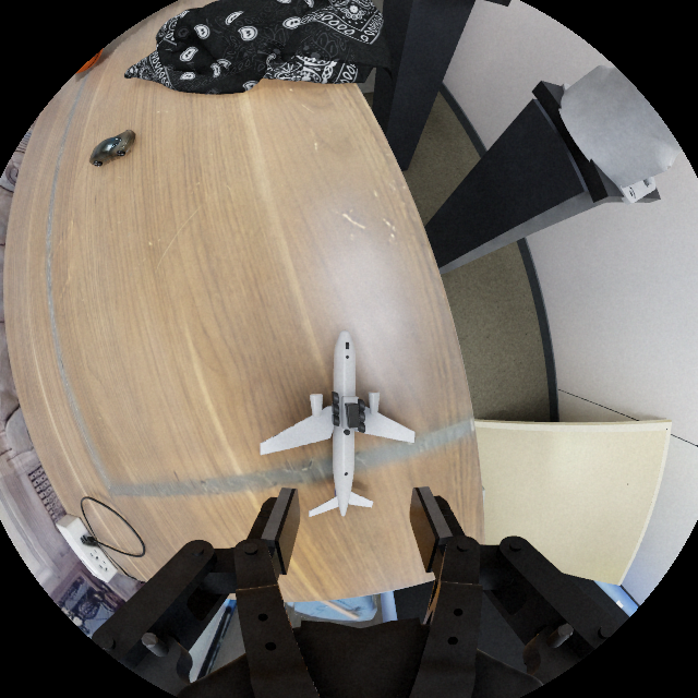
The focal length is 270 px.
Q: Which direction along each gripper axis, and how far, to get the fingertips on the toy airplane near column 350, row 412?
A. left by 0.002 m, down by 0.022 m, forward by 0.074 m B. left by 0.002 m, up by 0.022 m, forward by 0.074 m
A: B
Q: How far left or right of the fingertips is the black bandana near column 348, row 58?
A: Left by 0.004 m
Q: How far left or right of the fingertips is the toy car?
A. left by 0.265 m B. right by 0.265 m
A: A
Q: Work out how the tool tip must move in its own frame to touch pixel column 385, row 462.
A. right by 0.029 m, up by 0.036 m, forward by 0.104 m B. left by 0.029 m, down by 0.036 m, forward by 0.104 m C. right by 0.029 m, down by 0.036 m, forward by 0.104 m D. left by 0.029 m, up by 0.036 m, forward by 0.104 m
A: C
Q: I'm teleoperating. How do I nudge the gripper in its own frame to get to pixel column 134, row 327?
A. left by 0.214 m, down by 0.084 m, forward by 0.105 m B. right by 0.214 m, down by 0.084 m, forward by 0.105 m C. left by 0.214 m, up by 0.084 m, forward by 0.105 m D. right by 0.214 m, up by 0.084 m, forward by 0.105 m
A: C
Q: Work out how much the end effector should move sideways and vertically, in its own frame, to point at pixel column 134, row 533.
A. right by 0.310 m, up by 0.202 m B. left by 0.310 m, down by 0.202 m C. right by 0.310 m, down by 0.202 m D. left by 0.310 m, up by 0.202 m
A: B
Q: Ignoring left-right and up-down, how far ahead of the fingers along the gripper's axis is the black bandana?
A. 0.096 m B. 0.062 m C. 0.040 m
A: B
